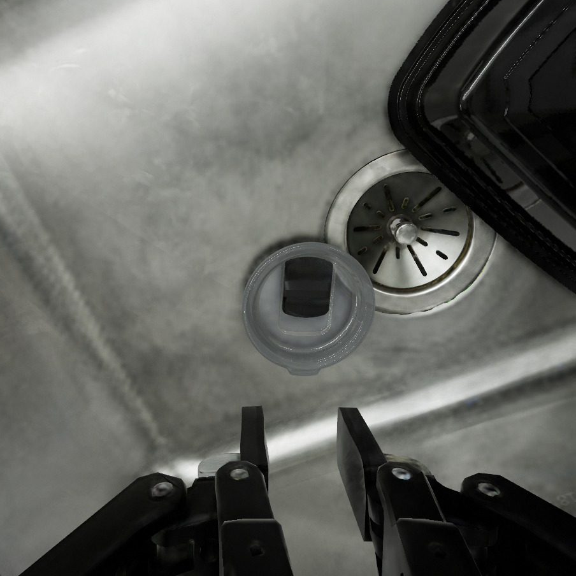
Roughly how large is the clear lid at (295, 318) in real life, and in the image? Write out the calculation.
Real span ≈ 8.8 cm
Edge pixels: (260, 354), (355, 259)
Apparent span = √((355 − 260)² + (354 − 259)²) = 134 px
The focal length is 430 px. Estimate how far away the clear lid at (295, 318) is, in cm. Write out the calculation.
Depth = focal length × real span ÷ apparent span = 430 × 8.8 ÷ 134 = 28.2 cm
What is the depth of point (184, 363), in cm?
31.6
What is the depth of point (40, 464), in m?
0.249
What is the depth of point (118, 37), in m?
0.250
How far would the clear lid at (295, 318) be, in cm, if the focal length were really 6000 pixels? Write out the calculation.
Depth = focal length × real span ÷ apparent span = 6000 × 8.8 ÷ 134 = 394.0 cm
